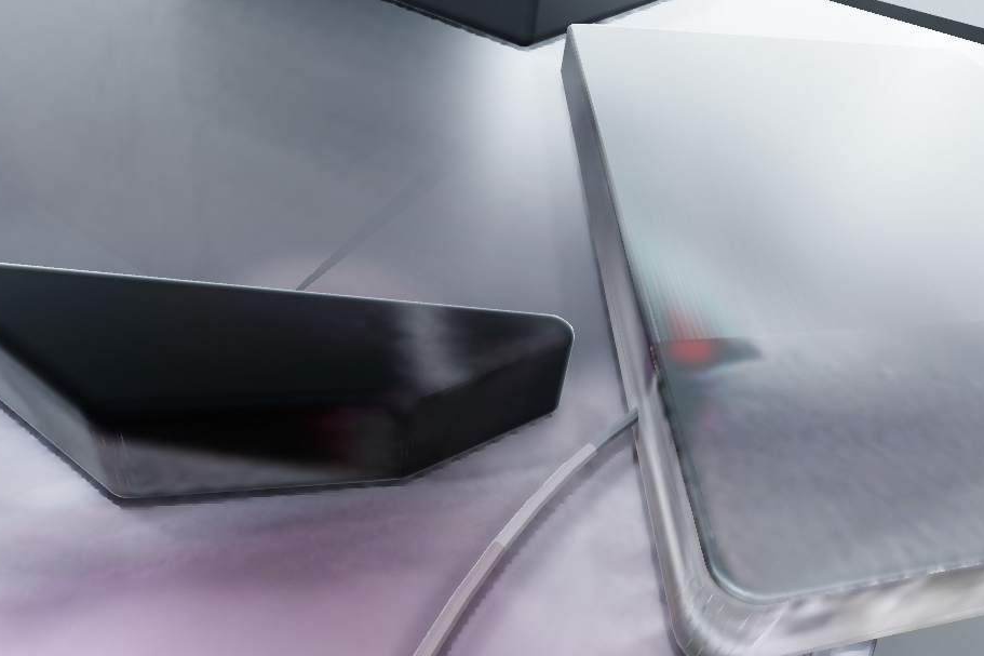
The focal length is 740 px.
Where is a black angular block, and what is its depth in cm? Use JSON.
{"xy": [277, 383], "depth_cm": 14.7}
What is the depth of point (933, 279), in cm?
22.1
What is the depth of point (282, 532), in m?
0.153
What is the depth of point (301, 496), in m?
0.160
